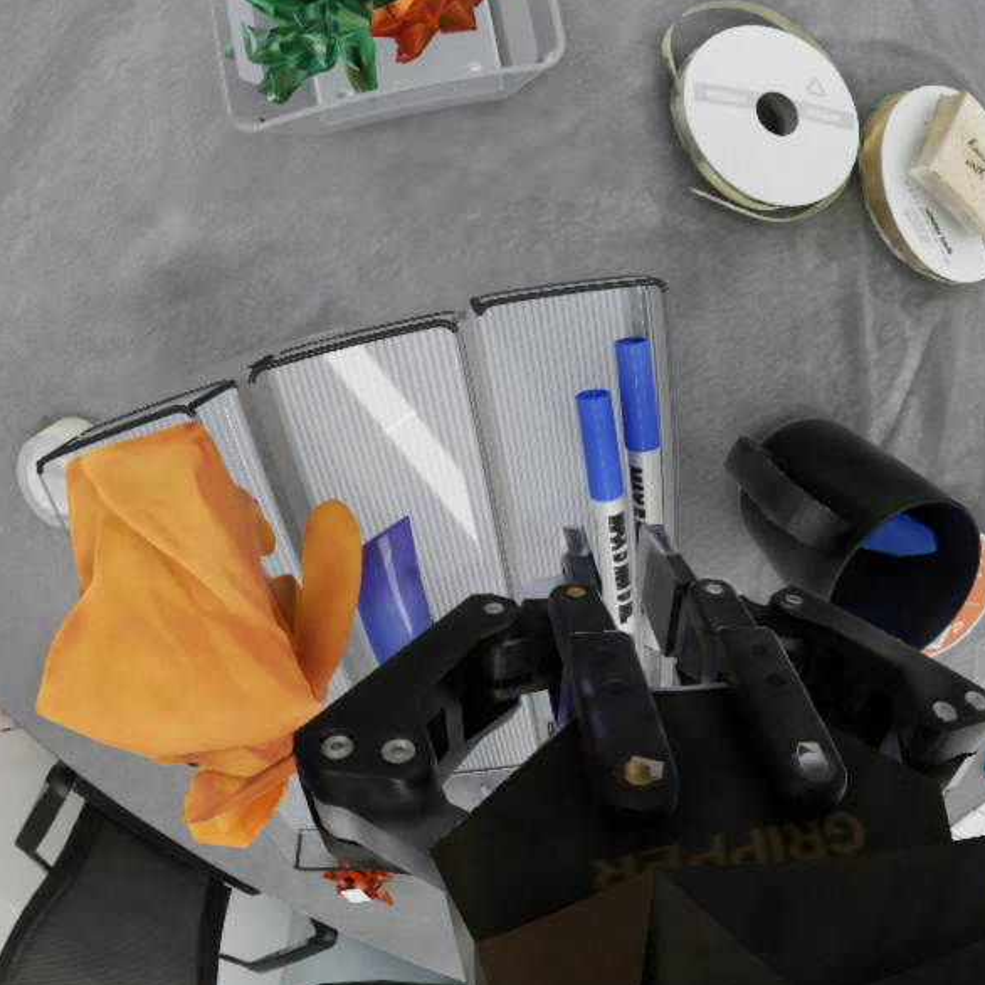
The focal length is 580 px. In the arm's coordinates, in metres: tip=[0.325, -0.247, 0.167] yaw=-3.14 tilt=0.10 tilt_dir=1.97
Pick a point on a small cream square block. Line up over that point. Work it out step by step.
Small cream square block: at (974, 194)
Where the gripper would land: (566, 442)
Offset right in the image: about 0.174 m
Offset up in the image: about 0.142 m
Image right, in the arm's axes = (cos(yaw), sin(yaw)) = (cos(-3.14), sin(-3.14)) = (-1.000, -0.002)
Image up, in the arm's axes = (-sin(yaw), cos(yaw)) = (0.002, -1.000)
Move = offset right * image right + offset up * image up = 0.174 * (-1.000, -0.002) + 0.142 * (0.002, -1.000) = (-0.174, -0.142) m
Target = tip + move = (0.325, -0.247) + (-0.174, -0.142) = (0.151, -0.389) m
Distance to move = sqrt((-0.174)^2 + (-0.142)^2) = 0.225 m
Lined up before the move (within 0.02 m)? 0.225 >= 0.02, so no
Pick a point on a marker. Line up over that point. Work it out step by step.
Marker: at (619, 572)
Where the gripper would land: (566, 442)
Offset right in the image: about 0.027 m
Offset up in the image: about -0.061 m
Image right, in the arm's axes = (cos(yaw), sin(yaw)) = (cos(-3.14), sin(-3.14)) = (-1.000, -0.002)
Image up, in the arm's axes = (-sin(yaw), cos(yaw)) = (0.002, -1.000)
Move = offset right * image right + offset up * image up = 0.027 * (-1.000, -0.002) + (-0.061) * (0.002, -1.000) = (-0.027, 0.061) m
Target = tip + move = (0.325, -0.247) + (-0.027, 0.061) = (0.298, -0.186) m
Distance to move = sqrt((-0.027)^2 + 0.061^2) = 0.067 m
Lined up before the move (within 0.02 m)? 0.067 >= 0.02, so no
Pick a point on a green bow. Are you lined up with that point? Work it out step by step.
Green bow: at (333, 17)
Where the gripper would land: (566, 442)
Offset right in the image: about -0.080 m
Offset up in the image: about 0.171 m
Image right, in the arm's axes = (cos(yaw), sin(yaw)) = (cos(-3.14), sin(-3.14)) = (-1.000, -0.002)
Image up, in the arm's axes = (-sin(yaw), cos(yaw)) = (0.002, -1.000)
Move = offset right * image right + offset up * image up = -0.080 * (-1.000, -0.002) + 0.171 * (0.002, -1.000) = (0.080, -0.171) m
Target = tip + move = (0.325, -0.247) + (0.080, -0.171) = (0.405, -0.418) m
Distance to move = sqrt(0.080^2 + (-0.171)^2) = 0.189 m
Lined up (within 0.02 m)? 0.189 >= 0.02, so no
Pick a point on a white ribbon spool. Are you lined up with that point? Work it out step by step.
White ribbon spool: at (711, 93)
Where the gripper would land: (566, 442)
Offset right in the image: about 0.055 m
Offset up in the image: about 0.158 m
Image right, in the arm's axes = (cos(yaw), sin(yaw)) = (cos(-3.14), sin(-3.14)) = (-1.000, -0.002)
Image up, in the arm's axes = (-sin(yaw), cos(yaw)) = (0.002, -1.000)
Move = offset right * image right + offset up * image up = 0.055 * (-1.000, -0.002) + 0.158 * (0.002, -1.000) = (-0.055, -0.158) m
Target = tip + move = (0.325, -0.247) + (-0.055, -0.158) = (0.270, -0.405) m
Distance to move = sqrt((-0.055)^2 + (-0.158)^2) = 0.167 m
Lined up (within 0.02 m)? 0.167 >= 0.02, so no
